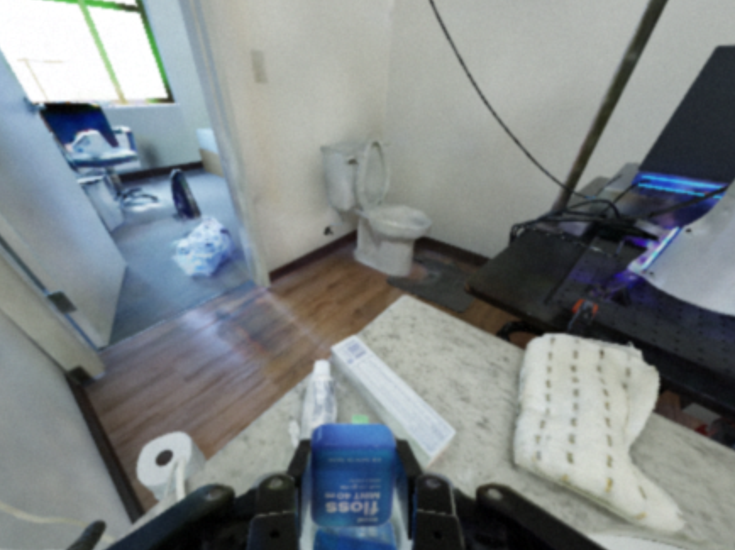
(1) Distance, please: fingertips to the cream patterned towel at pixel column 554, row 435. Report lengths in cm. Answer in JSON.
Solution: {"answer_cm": 19.4}
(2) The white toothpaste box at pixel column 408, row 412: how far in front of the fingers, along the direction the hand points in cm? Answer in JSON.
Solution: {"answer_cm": 10.9}
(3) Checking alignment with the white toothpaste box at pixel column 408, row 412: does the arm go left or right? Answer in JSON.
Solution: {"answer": "right"}
